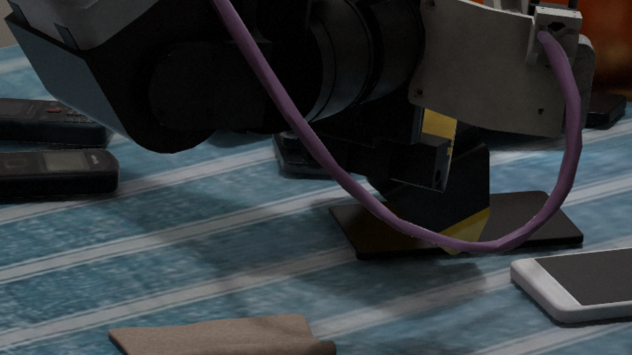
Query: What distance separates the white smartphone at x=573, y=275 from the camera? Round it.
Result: 1.3m
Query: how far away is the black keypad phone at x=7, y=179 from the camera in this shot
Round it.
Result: 1.4m
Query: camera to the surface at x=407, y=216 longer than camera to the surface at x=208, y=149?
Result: no
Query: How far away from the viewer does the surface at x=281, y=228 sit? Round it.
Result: 1.4m
